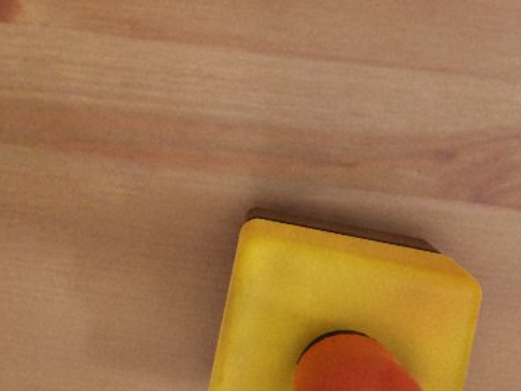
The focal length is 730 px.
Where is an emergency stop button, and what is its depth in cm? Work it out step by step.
Location: (361, 324)
Opposite edges: (218, 334), (464, 385)
Span in pixels = sqrt((464 - 218)^2 + (385 - 334)^2) = 251 px
Actual span ≈ 7.4 cm
Depth = focal length * actual span / span in pixels = 730 * 7.4 / 251 = 21.5 cm
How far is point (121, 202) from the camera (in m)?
0.285
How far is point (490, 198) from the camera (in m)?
0.278
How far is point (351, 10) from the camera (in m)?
0.280
